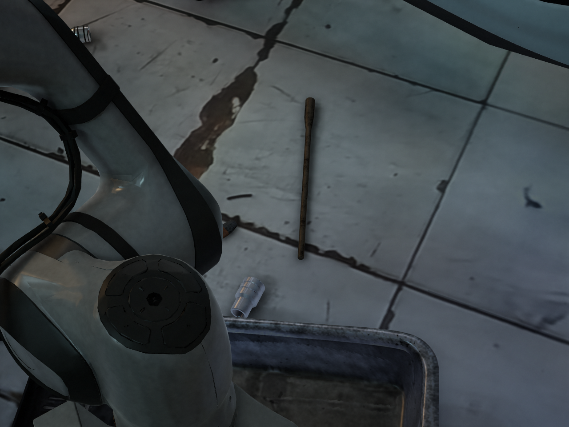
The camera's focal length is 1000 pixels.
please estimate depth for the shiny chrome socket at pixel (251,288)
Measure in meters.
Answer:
1.085 m
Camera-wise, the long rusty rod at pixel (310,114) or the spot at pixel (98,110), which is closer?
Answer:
the spot at pixel (98,110)
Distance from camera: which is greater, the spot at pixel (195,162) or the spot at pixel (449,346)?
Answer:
the spot at pixel (195,162)
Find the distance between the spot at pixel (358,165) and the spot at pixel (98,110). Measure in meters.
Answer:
0.591 m
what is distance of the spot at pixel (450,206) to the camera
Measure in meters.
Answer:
1.183 m
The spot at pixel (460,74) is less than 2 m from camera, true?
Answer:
yes
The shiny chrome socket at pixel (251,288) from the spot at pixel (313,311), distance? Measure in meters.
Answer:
0.073 m
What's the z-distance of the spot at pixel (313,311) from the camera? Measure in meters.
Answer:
1.097 m
